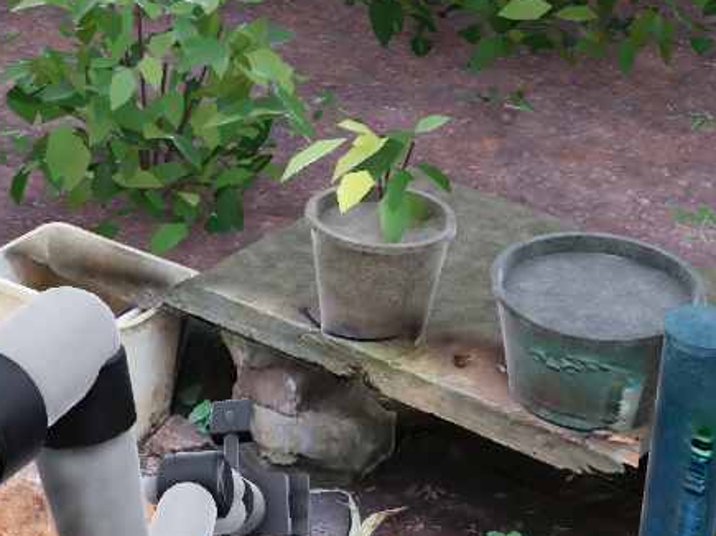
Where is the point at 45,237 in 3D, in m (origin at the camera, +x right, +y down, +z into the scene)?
(-0.451, -0.044, 3.201)

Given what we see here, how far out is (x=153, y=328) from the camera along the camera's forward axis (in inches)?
119.10

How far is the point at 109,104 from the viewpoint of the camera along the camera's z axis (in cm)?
346.3

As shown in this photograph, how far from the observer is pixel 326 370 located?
9.573ft

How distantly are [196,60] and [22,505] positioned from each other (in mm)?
896

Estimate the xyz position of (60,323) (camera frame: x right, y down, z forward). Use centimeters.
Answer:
(-22.0, 4.1, 163.9)

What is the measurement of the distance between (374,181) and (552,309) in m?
0.318

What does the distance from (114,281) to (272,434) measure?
35.5 centimetres

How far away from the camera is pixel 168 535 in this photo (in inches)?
76.28

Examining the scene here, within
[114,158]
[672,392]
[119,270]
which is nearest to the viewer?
[672,392]

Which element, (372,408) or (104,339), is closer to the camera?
(104,339)

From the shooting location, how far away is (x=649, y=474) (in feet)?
8.717

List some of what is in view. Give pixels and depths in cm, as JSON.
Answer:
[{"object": "big pot", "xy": [560, 290], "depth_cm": 272.7}, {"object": "leaf cutting", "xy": [362, 533], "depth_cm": 292.2}]

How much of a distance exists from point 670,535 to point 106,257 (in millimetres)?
965

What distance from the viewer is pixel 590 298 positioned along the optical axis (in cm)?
271.3

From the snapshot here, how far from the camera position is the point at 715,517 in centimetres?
266.7

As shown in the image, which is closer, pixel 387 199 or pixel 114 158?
pixel 387 199

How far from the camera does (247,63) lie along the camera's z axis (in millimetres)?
3604
